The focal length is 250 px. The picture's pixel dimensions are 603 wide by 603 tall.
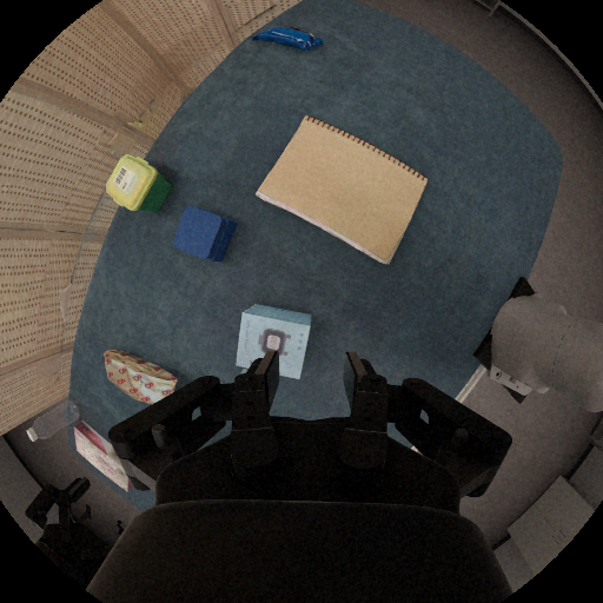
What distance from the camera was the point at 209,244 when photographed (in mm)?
292

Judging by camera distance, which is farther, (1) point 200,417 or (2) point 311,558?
(1) point 200,417

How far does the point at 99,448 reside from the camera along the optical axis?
15.43 inches

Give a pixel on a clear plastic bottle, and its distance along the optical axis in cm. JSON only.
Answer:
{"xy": [63, 412], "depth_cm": 36.8}

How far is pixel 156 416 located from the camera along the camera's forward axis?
72 millimetres

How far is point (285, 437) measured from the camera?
2.74 inches

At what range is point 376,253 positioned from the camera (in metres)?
0.329

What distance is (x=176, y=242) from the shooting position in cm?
29.4

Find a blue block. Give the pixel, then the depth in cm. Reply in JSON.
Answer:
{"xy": [209, 240], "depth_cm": 29.2}

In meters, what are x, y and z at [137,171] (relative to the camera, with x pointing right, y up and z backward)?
(-0.235, 0.186, -0.267)

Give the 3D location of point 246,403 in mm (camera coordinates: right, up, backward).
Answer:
(-19, -35, -80)

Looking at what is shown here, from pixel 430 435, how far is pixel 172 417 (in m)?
0.098

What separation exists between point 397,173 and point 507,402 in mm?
1652

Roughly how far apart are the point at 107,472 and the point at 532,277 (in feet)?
6.745

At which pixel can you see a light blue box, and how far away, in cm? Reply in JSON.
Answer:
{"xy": [265, 337], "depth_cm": 28.9}

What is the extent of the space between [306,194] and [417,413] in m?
0.305

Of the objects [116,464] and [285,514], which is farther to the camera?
[116,464]

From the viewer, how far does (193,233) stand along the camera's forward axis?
0.292 m

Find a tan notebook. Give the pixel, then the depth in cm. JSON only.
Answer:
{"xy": [349, 186], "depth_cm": 31.8}

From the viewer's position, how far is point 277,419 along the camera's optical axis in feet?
0.265

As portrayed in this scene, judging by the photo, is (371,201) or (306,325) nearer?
(306,325)

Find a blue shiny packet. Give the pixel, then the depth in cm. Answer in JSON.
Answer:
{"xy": [303, 40], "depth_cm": 27.1}
